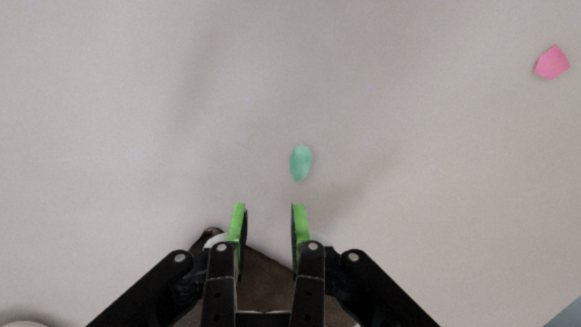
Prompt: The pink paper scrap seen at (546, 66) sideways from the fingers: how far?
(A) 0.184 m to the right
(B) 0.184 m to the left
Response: A

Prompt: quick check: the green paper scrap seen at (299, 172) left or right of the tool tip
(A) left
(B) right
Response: B

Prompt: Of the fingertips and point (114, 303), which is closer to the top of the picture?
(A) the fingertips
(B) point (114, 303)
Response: A

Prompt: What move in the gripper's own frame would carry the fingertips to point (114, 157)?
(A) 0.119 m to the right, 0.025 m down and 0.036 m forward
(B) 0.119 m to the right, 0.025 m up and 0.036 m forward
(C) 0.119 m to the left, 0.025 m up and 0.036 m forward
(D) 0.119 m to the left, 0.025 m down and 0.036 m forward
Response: C

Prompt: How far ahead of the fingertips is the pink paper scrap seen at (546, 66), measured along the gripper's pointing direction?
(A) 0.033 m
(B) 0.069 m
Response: A

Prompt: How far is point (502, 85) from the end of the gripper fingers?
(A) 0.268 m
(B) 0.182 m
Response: B

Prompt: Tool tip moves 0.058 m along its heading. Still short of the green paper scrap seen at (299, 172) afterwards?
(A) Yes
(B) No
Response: B

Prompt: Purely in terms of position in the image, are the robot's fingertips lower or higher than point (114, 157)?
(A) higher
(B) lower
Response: B

